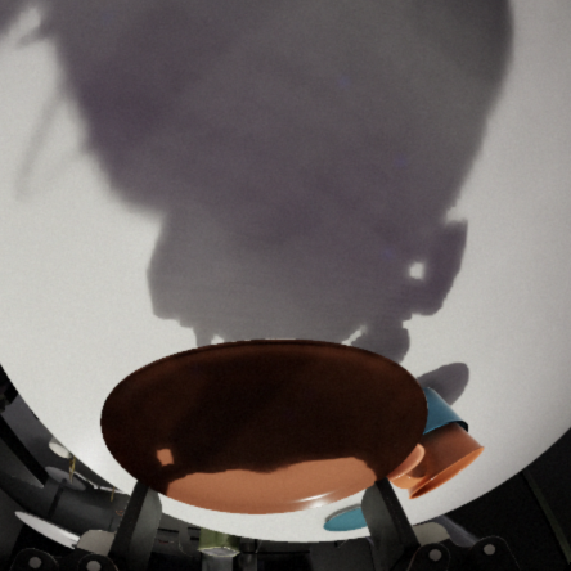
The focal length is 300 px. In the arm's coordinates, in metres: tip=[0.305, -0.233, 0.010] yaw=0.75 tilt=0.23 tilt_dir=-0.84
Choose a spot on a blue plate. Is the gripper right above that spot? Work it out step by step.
Blue plate: at (341, 524)
Where the gripper would land: (259, 369)
Error right in the picture ~ 0.118 m
Error up in the picture ~ -0.307 m
Picture right, in the arm's axes = (cos(yaw), sin(yaw)) = (cos(0.75), sin(0.75)) = (0.732, 0.682)
Picture up, in the arm's axes = (-sin(yaw), cos(yaw)) = (-0.682, 0.732)
Move = error right * picture right + error up * picture up = 0.118 * (0.732, 0.682) + (-0.307) * (-0.682, 0.732) = (0.296, -0.144) m
New position = tip + move = (0.305, -0.233) + (0.296, -0.144) = (0.601, -0.377) m
Length of the move = sqrt(0.296**2 + (-0.144)**2) = 0.329 m
Lined up (within 0.02 m)? 0.329 >= 0.02, so no
